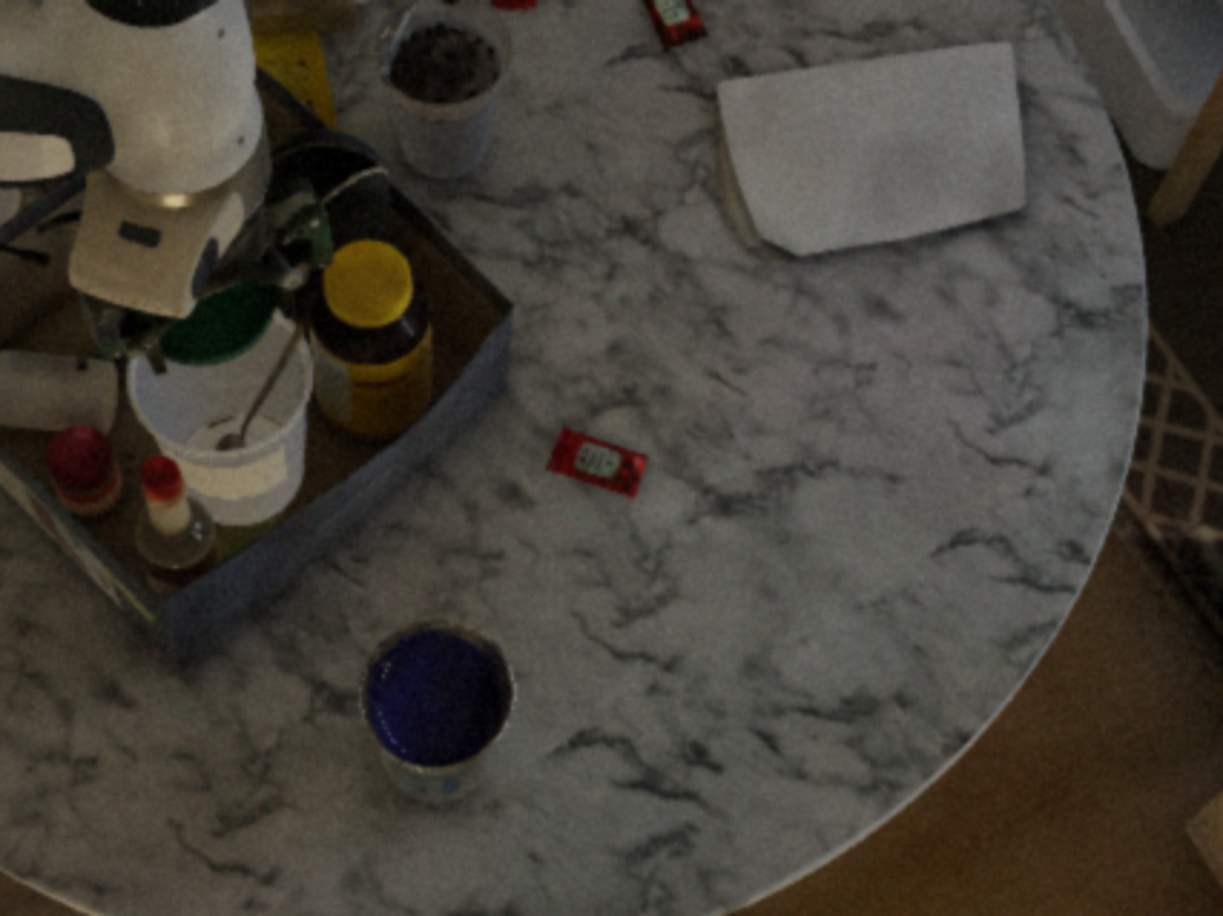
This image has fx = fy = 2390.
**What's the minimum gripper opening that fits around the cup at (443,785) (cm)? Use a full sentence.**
Side to side, the width of the cup at (443,785) is about 9 cm.

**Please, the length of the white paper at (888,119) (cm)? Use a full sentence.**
A ruler laid along the white paper at (888,119) would read about 23 cm.

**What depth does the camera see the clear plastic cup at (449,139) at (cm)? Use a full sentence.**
The depth of the clear plastic cup at (449,139) is 166 cm.

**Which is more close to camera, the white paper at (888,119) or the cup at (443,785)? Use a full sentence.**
Of the white paper at (888,119) and the cup at (443,785), the one in front from the camera's view is the cup.

